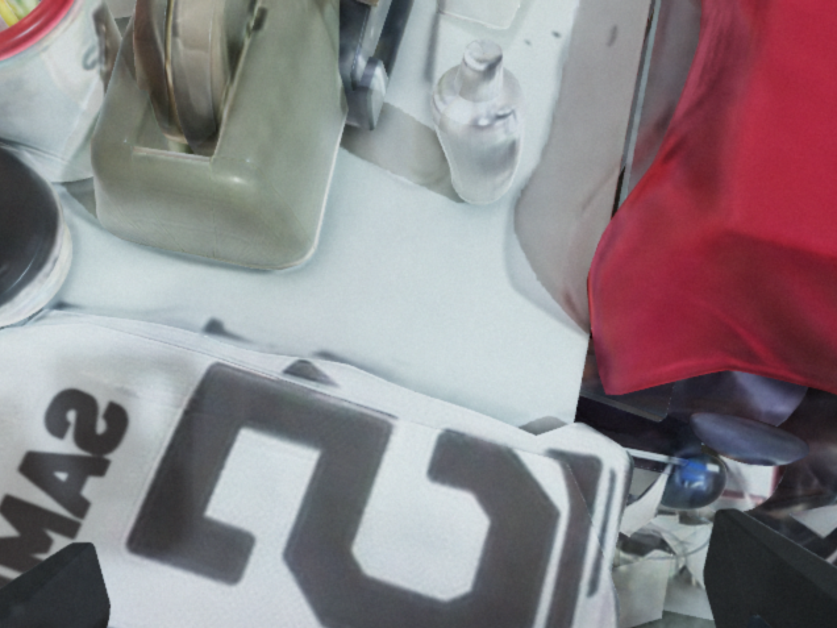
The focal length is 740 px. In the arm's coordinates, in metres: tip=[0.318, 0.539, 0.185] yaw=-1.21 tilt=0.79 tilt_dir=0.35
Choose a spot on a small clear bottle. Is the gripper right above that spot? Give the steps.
Small clear bottle: pixel (465, 103)
Where the gripper would land: (413, 562)
Error right in the image ≈ 0.023 m
Error up in the image ≈ 0.165 m
Image right, in the arm's axes = (cos(yaw), sin(yaw)) = (cos(-1.21), sin(-1.21)) = (0.353, -0.936)
Image up, in the arm's axes = (-sin(yaw), cos(yaw)) = (0.936, 0.353)
Move = error right × image right + error up × image up = 0.023 × (0.353, -0.936) + 0.165 × (0.936, 0.353) = (0.163, 0.037) m
New position = tip + move = (0.318, 0.539) + (0.163, 0.037) = (0.481, 0.576) m
Distance to move = √(0.163² + 0.037²) = 0.167 m
Lined up (within 0.02 m)? 0.167 ≥ 0.02, so no
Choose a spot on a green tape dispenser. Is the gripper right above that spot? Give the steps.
Green tape dispenser: pixel (253, 148)
Where the gripper would land: (413, 562)
Error right in the image ≈ -0.057 m
Error up in the image ≈ 0.147 m
Image right, in the arm's axes = (cos(yaw), sin(yaw)) = (cos(-1.21), sin(-1.21)) = (0.353, -0.936)
Image up, in the arm's axes = (-sin(yaw), cos(yaw)) = (0.936, 0.353)
Move = error right × image right + error up × image up = -0.057 × (0.353, -0.936) + 0.147 × (0.936, 0.353) = (0.117, 0.105) m
New position = tip + move = (0.318, 0.539) + (0.117, 0.105) = (0.435, 0.644) m
Distance to move = √(0.117² + 0.105²) = 0.157 m
Lined up (within 0.02 m)? 0.157 ≥ 0.02, so no
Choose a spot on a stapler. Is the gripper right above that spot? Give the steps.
Stapler: pixel (371, 53)
Where the gripper would land: (413, 562)
Error right in the image ≈ -0.016 m
Error up in the image ≈ 0.234 m
Image right, in the arm's axes = (cos(yaw), sin(yaw)) = (cos(-1.21), sin(-1.21)) = (0.353, -0.936)
Image up, in the arm's axes = (-sin(yaw), cos(yaw)) = (0.936, 0.353)
Move = error right × image right + error up × image up = -0.016 × (0.353, -0.936) + 0.234 × (0.936, 0.353) = (0.213, 0.098) m
New position = tip + move = (0.318, 0.539) + (0.213, 0.098) = (0.531, 0.637) m
Distance to move = √(0.213² + 0.098²) = 0.234 m
Lined up (within 0.02 m)? 0.234 ≥ 0.02, so no
